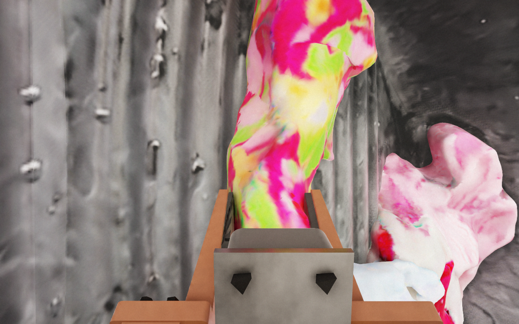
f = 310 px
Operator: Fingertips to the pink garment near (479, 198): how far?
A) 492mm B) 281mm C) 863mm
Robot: B) 281mm
